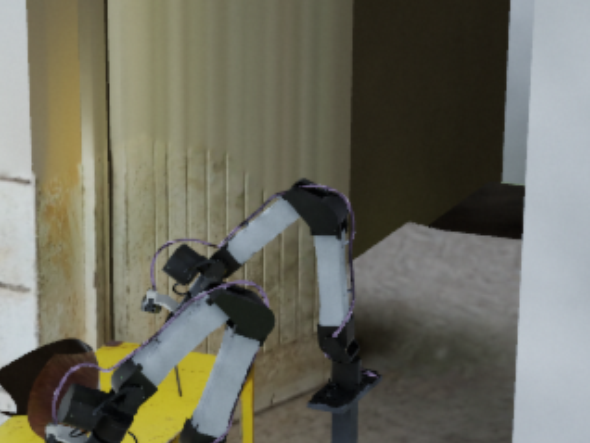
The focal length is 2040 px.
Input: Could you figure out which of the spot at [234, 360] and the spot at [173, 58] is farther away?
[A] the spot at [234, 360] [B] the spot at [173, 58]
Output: [B] the spot at [173, 58]
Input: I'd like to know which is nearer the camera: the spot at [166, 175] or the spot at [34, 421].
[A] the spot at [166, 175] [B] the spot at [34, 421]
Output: [B] the spot at [34, 421]
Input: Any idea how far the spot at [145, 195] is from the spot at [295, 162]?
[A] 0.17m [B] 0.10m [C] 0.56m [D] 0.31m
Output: [C] 0.56m
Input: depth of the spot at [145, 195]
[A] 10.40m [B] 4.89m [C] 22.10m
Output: [B] 4.89m
